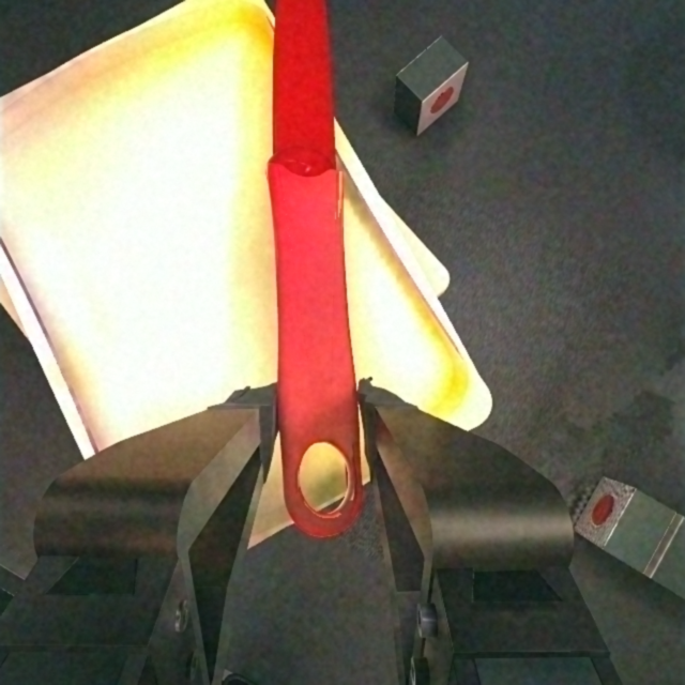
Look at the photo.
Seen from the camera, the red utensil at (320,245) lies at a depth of 5.9 in.
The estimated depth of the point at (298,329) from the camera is 5.5 in.
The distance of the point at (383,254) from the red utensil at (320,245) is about 2.0 in.
